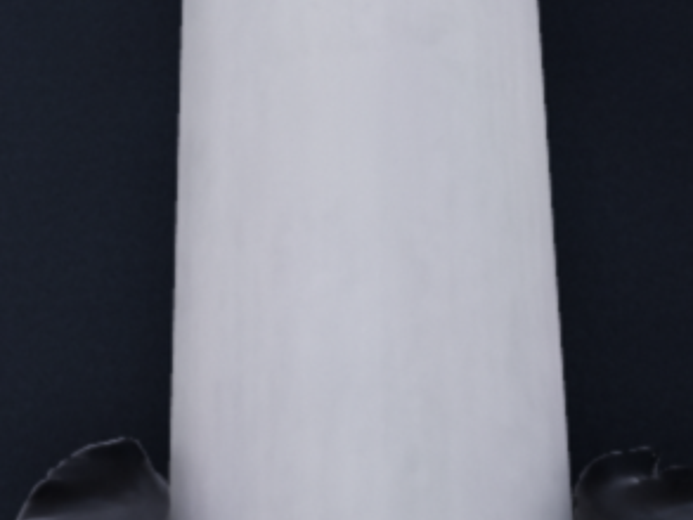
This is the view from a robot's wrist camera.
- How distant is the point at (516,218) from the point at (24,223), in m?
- around 0.063 meters
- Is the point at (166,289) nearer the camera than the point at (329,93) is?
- no
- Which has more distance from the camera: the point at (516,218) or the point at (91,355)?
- the point at (91,355)
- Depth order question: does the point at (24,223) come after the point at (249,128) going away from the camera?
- yes
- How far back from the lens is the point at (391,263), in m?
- around 0.094 meters
